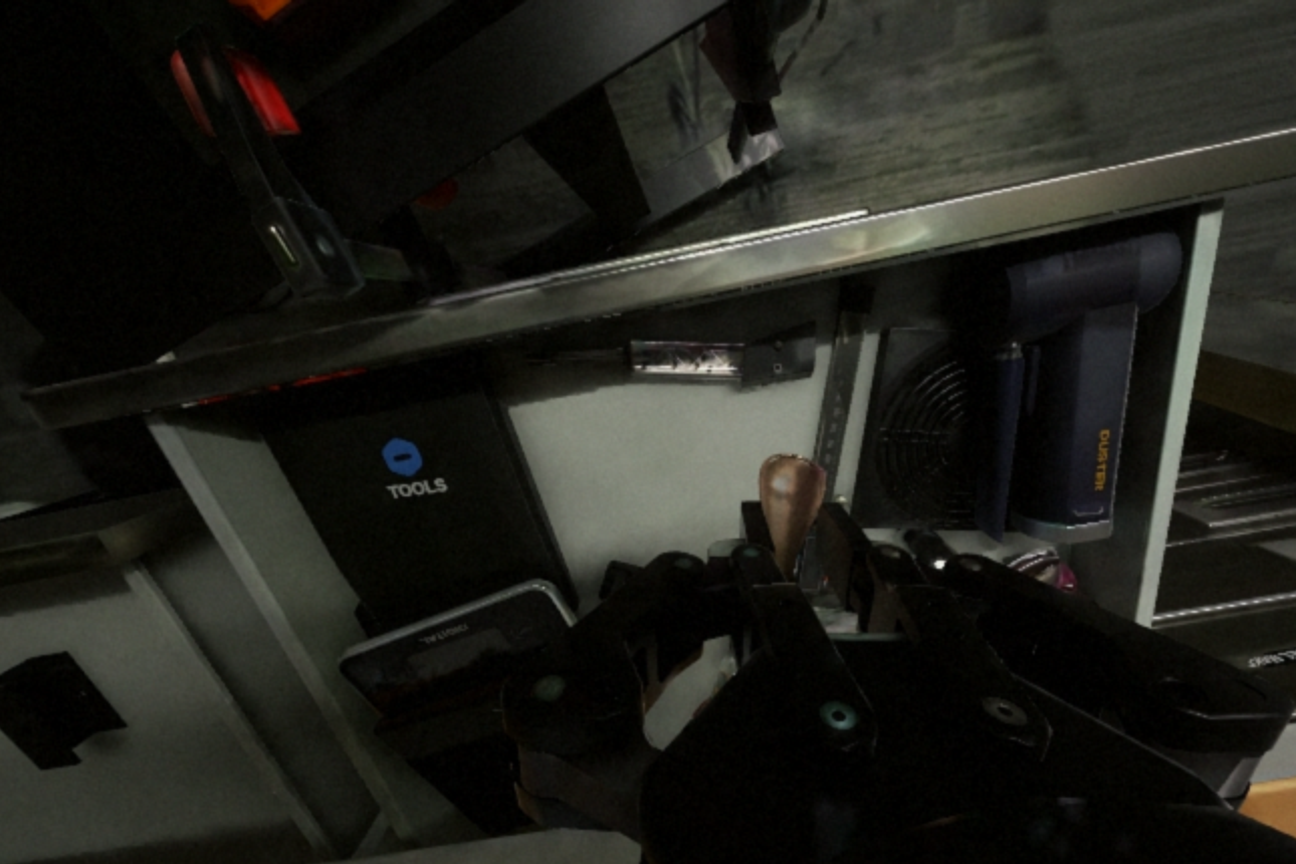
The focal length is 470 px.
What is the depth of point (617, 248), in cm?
96.7
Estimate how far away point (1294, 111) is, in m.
0.903
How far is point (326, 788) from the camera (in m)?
0.363
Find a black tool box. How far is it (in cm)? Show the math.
Position in the image: (394, 469)
Edge pixels: (323, 542), (528, 465)
Span in the image = sqrt((528 - 323)**2 + (542 - 465)**2) = 219 px
Physical span ~ 13.4 cm
Depth = focal length * physical span / span in the image = 470 * 13.4 / 219 = 28.8 cm
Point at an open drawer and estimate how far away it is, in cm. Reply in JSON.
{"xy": [706, 453], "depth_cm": 29.9}
